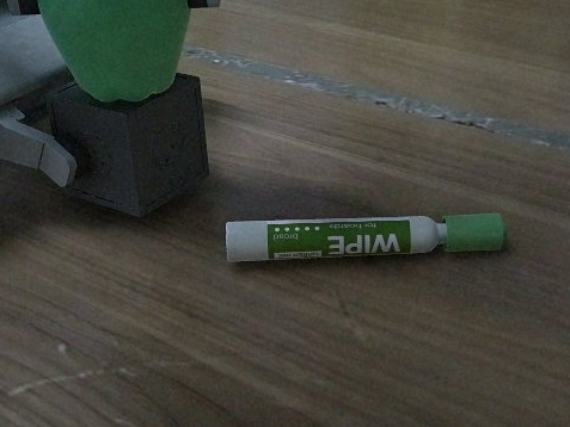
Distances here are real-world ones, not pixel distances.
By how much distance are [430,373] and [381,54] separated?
13.56 inches

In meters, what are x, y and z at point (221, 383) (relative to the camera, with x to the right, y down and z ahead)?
(-0.024, 0.065, 0.379)

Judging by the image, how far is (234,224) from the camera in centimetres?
44.8

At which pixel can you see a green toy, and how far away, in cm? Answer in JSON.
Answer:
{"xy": [100, 31], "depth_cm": 43.1}

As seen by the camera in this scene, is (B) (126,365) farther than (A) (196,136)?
No

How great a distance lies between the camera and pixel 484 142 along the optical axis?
55.2 centimetres

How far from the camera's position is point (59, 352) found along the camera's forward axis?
0.401m

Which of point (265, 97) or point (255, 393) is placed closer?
point (255, 393)

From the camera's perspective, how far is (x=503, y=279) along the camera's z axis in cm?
43.3

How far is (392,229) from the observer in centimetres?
44.5

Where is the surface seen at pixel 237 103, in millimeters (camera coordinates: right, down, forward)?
(-30, -68, 617)

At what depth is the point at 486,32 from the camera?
70.6 centimetres

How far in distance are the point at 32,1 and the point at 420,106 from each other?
0.810ft

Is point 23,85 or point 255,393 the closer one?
point 255,393

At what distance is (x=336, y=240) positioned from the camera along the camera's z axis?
1.456 ft

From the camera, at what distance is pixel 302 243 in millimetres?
444

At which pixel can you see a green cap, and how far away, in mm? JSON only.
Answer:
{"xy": [476, 237], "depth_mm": 445}

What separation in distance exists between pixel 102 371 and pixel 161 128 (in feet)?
0.444

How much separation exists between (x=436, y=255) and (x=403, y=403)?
0.104m
